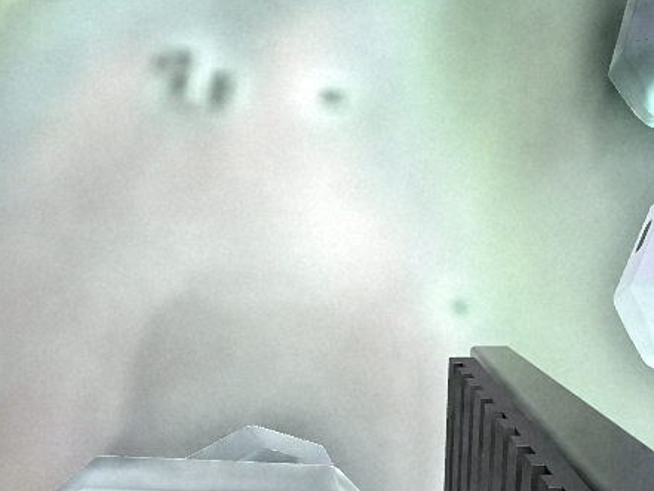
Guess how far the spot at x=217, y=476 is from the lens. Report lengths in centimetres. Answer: roughly 12.6 centimeters
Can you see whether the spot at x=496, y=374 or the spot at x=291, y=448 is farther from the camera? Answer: the spot at x=291, y=448
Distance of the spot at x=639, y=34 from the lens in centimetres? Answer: roughly 18.3 centimeters
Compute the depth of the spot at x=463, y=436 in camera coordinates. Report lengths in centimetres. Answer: roughly 9.2 centimeters
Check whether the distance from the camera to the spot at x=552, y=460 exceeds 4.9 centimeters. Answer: yes
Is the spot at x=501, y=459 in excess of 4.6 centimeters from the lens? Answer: yes
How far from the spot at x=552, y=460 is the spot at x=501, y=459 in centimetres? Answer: roughly 0.8 centimeters
